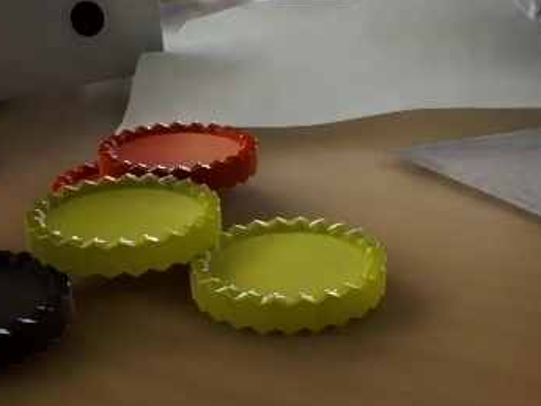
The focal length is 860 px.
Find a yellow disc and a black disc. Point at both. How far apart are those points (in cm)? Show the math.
Yellow disc: pixel (252, 284), depth ~ 13.6 cm
Black disc: pixel (19, 317), depth ~ 12.6 cm
Offset in the image plane ~ 3.3 cm
Depth offset = 13.6 - 12.6 = 1.0 cm
Straight-line distance = sqrt(offset in the image plane**2 + depth offset**2) = sqrt(3.3**2 + 1.0**2) = 3.4 cm
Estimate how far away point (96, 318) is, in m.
0.135
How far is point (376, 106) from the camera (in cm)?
21.3
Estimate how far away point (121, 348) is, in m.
0.127
